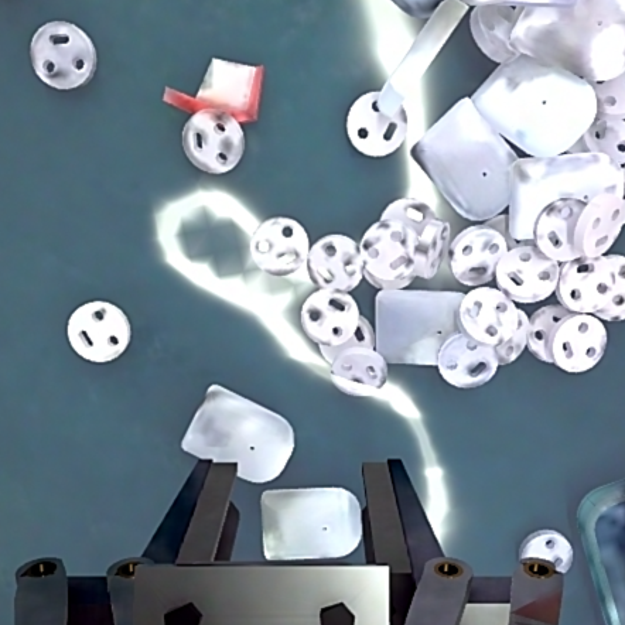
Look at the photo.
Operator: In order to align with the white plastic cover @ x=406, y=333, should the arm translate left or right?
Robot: right
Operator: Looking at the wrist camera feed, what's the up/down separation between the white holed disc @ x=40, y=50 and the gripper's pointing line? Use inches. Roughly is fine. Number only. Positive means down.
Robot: -5
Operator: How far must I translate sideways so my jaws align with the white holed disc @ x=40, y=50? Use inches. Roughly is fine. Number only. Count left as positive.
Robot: +3
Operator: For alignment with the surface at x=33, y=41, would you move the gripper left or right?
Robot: left
